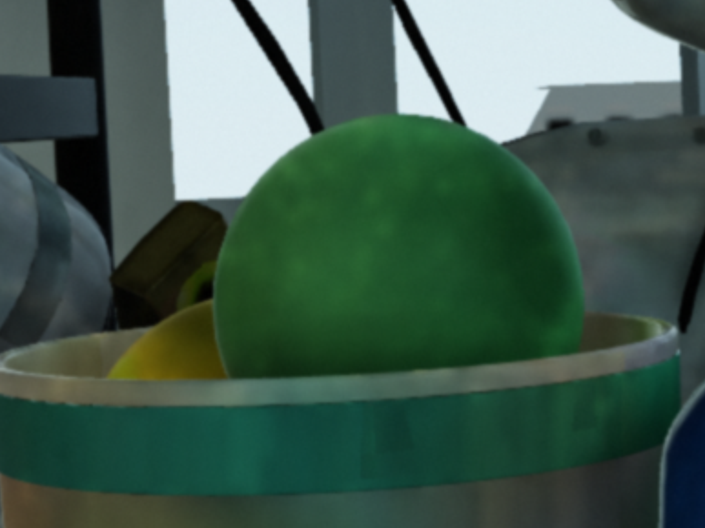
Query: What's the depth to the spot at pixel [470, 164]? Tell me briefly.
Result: It's roughly 40.1 cm from the lens.
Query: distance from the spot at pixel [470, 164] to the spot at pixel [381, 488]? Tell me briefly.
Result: Somewhere around 5.7 cm.
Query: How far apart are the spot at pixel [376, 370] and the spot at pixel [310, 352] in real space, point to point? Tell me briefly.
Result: Approximately 1.1 cm.
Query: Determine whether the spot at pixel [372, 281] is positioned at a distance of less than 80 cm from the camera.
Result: yes
